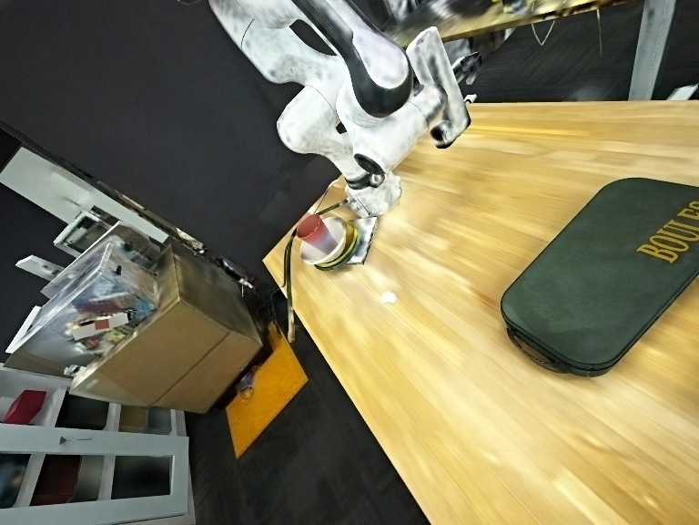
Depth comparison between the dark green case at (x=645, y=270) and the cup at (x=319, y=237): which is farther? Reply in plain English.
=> Of the dark green case at (x=645, y=270) and the cup at (x=319, y=237), the more remote from the camera is the cup.
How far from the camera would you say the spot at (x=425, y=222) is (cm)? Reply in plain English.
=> The estimated depth of the spot at (x=425, y=222) from the camera is 72.4 centimetres.
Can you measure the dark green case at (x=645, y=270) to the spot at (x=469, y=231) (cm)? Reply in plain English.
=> A string stretched from the dark green case at (x=645, y=270) to the spot at (x=469, y=231) would measure 30.8 centimetres.
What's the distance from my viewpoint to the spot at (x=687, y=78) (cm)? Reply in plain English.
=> The photo places the spot at (x=687, y=78) at a depth of 126.6 centimetres.
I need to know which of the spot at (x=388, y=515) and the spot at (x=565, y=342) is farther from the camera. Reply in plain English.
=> Measured from the camera, the farther of the spot at (x=388, y=515) and the spot at (x=565, y=342) is the spot at (x=388, y=515).
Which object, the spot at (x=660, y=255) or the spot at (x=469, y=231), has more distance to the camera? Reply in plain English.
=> In this photo, of the spot at (x=660, y=255) and the spot at (x=469, y=231), the more distant one is the spot at (x=469, y=231).
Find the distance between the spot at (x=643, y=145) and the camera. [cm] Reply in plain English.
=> The camera is separated from the spot at (x=643, y=145) by 52.3 centimetres.
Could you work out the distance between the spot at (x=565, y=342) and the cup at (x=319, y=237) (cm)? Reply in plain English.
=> The Euclidean distance from the spot at (x=565, y=342) to the cup at (x=319, y=237) measures 56.3 centimetres.
